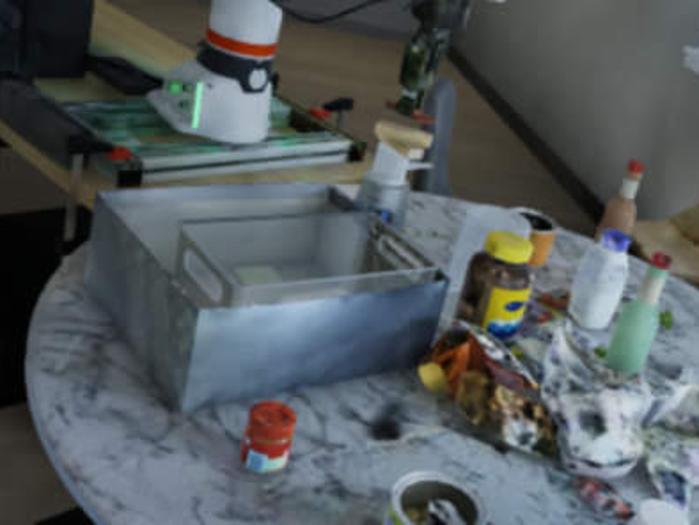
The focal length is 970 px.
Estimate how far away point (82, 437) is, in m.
0.87
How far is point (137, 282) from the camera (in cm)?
99.4
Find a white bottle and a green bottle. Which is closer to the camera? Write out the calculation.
White bottle: pixel (605, 265), depth ≈ 130.7 cm
Green bottle: pixel (641, 314), depth ≈ 118.0 cm
Depths: 118.0 < 130.7
Closer to the camera: green bottle
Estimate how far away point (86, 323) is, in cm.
103.4
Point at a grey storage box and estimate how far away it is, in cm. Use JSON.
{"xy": [210, 364], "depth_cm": 93.1}
